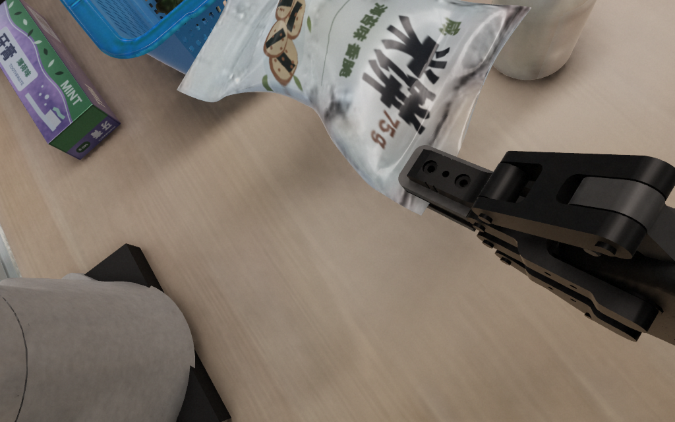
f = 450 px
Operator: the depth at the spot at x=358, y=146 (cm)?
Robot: 22.4 centimetres
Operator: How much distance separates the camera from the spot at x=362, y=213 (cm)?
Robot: 37.7 centimetres
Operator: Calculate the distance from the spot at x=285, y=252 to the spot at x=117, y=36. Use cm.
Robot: 21.2 centimetres
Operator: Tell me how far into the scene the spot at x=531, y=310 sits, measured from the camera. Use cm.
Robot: 33.1 centimetres
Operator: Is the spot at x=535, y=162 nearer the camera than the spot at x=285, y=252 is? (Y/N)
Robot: Y
